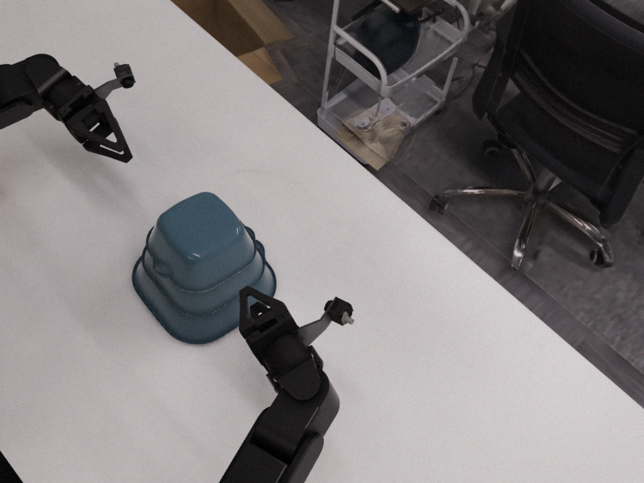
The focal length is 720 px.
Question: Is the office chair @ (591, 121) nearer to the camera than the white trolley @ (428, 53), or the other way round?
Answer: office chair

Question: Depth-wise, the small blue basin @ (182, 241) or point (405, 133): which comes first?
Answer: small blue basin @ (182, 241)

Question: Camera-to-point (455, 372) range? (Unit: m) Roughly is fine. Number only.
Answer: 1.2

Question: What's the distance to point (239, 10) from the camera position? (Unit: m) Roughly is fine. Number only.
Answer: 2.3

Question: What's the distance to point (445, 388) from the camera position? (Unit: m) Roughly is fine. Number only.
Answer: 1.2

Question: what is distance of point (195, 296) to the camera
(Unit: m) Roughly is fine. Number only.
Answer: 1.1

